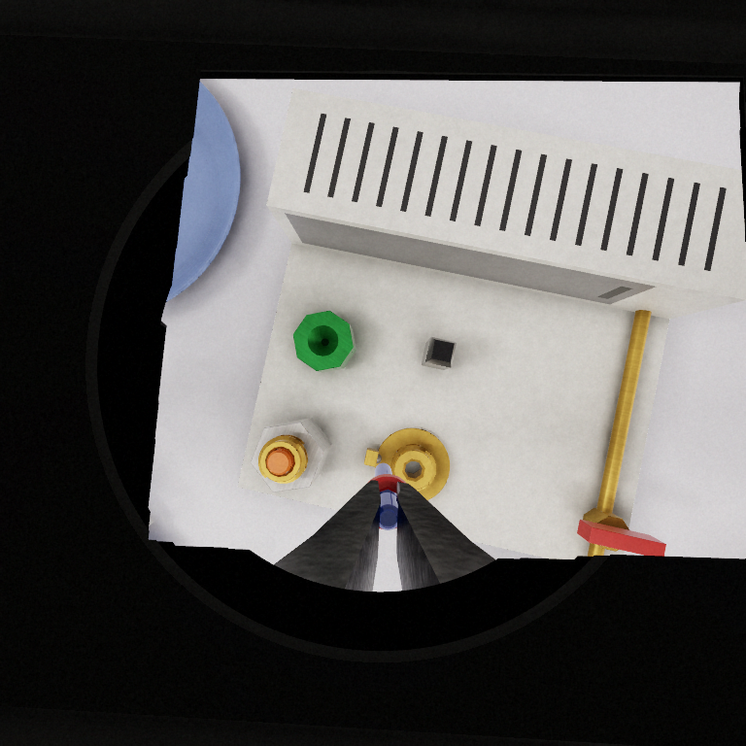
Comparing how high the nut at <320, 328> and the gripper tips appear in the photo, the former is higher.
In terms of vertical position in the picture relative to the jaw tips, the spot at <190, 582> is further down.
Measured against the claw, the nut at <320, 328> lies left.
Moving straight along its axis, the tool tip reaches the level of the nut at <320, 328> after 4.4 inches.
